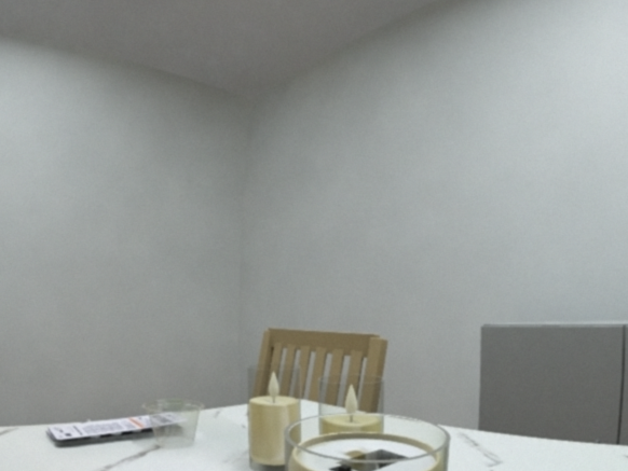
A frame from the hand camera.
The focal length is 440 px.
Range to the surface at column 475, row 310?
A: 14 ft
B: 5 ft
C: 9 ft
B

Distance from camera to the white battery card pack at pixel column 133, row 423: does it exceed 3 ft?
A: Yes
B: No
B

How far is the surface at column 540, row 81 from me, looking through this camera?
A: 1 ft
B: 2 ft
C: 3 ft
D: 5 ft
D

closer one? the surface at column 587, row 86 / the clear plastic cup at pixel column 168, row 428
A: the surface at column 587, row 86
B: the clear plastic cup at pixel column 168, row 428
B

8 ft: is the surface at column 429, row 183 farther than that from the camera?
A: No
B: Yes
A

